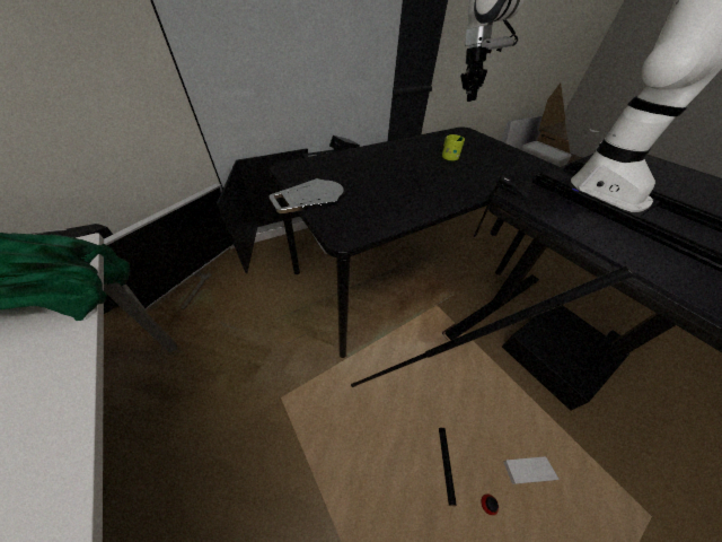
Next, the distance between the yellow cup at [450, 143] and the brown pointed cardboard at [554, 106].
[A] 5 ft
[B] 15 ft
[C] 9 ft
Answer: A
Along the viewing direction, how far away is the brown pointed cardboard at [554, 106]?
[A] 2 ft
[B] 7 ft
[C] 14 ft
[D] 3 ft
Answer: B
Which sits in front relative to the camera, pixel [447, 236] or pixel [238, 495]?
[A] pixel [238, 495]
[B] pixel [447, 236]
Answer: A
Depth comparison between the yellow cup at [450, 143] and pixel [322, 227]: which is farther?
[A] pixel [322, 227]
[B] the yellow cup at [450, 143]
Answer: B
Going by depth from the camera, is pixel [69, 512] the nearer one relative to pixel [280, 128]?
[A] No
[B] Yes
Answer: B
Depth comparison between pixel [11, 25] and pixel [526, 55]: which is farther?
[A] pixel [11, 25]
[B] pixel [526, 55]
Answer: B
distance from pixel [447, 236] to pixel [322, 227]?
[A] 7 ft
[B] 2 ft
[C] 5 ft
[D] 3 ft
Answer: C
